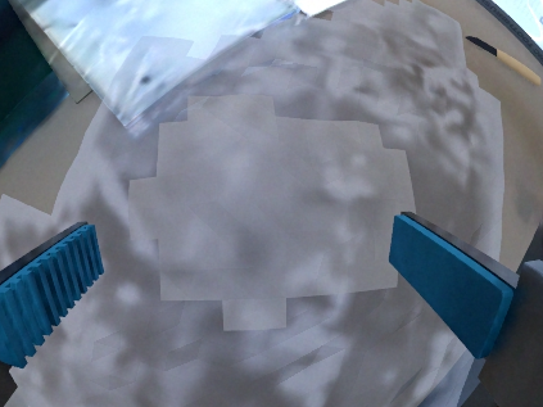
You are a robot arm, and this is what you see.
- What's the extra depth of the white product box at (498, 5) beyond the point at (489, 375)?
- 199 millimetres
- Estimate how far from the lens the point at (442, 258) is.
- 62 millimetres
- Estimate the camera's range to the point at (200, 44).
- 203 millimetres
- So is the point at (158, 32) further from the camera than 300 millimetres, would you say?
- no
